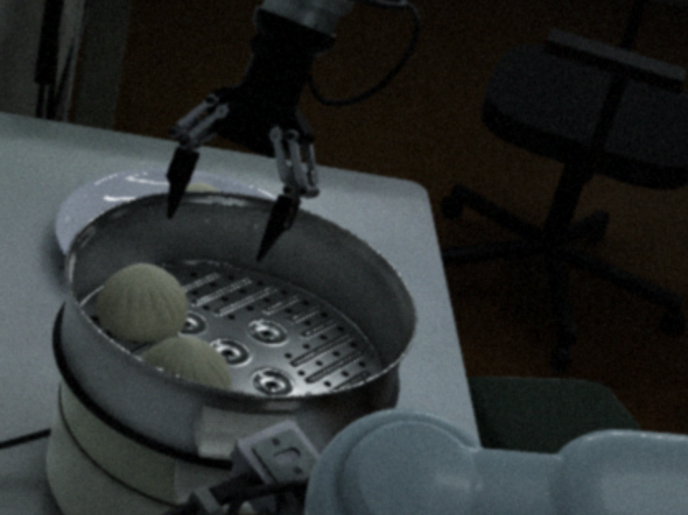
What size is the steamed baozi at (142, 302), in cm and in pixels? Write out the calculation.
True span ~ 7.6 cm
Edges: (97, 302), (187, 302)
Apparent span = 187 - 97 = 90 px
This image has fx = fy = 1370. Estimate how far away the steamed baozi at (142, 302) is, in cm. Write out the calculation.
Depth = focal length * true span / apparent span = 1370 * 7.6 / 90 = 115.7 cm
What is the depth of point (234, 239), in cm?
128.5
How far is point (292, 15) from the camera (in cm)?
108.4
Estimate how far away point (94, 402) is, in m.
1.078
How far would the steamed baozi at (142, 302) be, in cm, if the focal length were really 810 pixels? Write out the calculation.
Depth = focal length * true span / apparent span = 810 * 7.6 / 90 = 68.4 cm
